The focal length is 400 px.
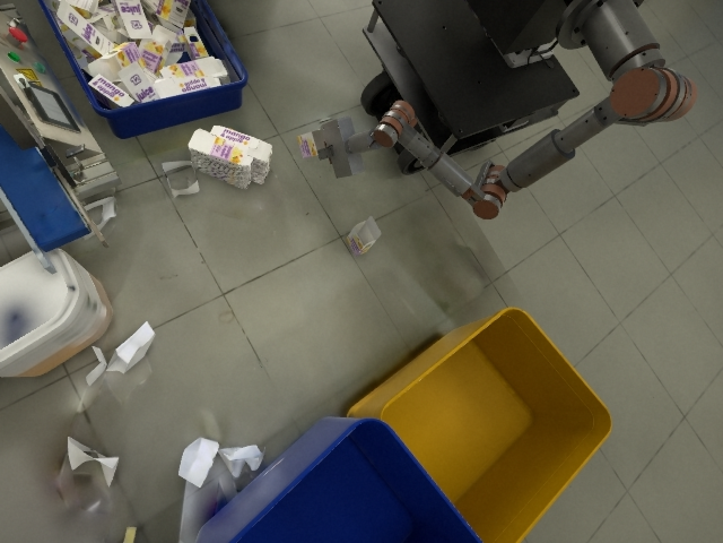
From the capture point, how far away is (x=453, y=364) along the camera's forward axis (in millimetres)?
1256

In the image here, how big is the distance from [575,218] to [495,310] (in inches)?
22.94

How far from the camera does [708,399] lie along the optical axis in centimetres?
153.0

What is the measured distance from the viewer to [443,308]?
1.31 m

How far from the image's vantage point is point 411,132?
3.027 feet

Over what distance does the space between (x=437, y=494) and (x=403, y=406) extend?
1.327ft

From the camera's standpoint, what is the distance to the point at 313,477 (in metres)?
1.04

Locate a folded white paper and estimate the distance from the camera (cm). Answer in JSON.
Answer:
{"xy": [125, 360], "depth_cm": 96.0}

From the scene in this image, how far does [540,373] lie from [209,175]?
3.688 ft

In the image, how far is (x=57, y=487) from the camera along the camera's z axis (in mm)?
893

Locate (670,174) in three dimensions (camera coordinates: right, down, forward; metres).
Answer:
(1.444, -0.452, 1.885)

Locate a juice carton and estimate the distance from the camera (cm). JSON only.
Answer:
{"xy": [96, 49], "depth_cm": 109.5}

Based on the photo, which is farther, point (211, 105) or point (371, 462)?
point (211, 105)

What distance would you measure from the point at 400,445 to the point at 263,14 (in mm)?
1511

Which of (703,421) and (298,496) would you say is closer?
(298,496)

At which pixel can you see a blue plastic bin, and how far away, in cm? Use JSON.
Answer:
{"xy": [157, 119], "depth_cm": 115.9}

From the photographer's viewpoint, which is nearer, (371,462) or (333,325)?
(371,462)

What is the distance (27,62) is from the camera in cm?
101.9

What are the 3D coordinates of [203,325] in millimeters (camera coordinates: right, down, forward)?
(-424, 144, 1085)

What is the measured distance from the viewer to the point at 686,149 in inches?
78.07
